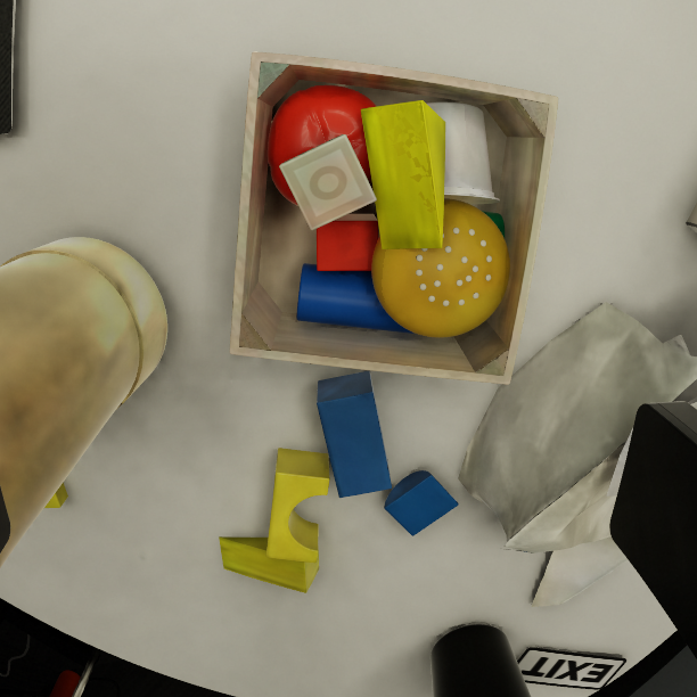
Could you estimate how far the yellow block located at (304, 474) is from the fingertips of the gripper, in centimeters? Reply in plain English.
The straight-line distance between the gripper tips and the yellow block located at (304, 474) is 24.5cm.

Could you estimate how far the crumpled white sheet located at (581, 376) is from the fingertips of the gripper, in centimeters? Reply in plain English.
The straight-line distance between the gripper tips and the crumpled white sheet located at (581, 376) is 25.8cm.

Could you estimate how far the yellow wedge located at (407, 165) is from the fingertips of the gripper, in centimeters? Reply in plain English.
The straight-line distance between the gripper tips and the yellow wedge located at (407, 165) is 18.1cm.

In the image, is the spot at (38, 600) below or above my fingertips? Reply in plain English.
The spot at (38, 600) appears below the fingertips in the image.

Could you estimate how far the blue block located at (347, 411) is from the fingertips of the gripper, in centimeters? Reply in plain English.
The straight-line distance between the gripper tips and the blue block located at (347, 411) is 22.4cm.

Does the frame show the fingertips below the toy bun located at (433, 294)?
Yes.

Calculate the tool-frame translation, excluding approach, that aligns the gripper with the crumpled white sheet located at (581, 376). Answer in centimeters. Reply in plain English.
The alignment correction needed for the crumpled white sheet located at (581, 376) in the end effector's frame is 14.9cm right and 7.1cm down.

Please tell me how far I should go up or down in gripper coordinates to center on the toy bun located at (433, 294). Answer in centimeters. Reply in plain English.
The up/down move of the end effector in its own frame that lines it up with the toy bun located at (433, 294) is 2.1cm down.

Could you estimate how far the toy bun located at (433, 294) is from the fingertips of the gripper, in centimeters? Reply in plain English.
The straight-line distance between the gripper tips and the toy bun located at (433, 294) is 18.6cm.

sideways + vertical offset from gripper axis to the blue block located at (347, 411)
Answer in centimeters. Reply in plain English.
The sideways and vertical offset from the gripper's axis to the blue block located at (347, 411) is 2.3cm right and 9.0cm down.

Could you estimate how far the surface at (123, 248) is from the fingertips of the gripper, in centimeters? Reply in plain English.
The straight-line distance between the gripper tips and the surface at (123, 248) is 25.9cm.

